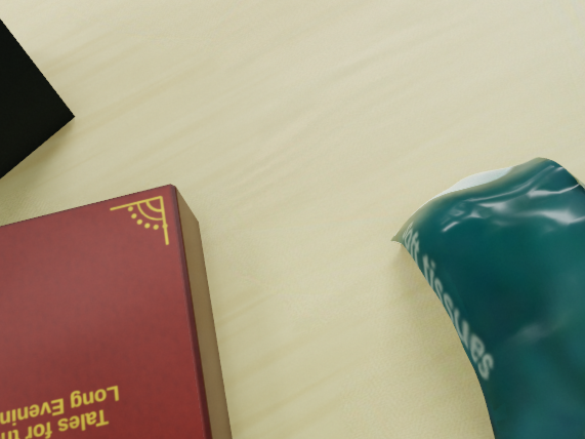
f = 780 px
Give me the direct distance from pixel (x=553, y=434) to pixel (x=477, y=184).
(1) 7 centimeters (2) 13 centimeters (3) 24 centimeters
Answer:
2
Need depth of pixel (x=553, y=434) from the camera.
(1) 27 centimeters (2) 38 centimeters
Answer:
2
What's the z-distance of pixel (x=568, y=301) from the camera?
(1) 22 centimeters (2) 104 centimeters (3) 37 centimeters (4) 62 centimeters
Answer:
3
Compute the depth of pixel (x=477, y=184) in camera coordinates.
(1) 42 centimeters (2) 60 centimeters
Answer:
1
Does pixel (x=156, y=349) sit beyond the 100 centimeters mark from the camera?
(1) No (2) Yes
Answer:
1
